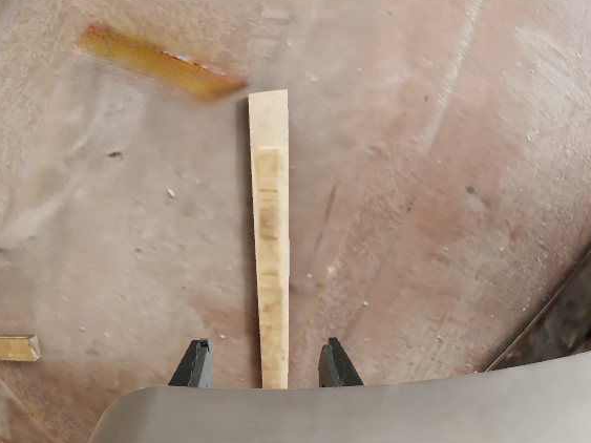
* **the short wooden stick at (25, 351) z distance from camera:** 155 millimeters.
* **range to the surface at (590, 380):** 18 millimeters.
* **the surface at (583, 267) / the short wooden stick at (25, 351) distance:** 294 millimeters.
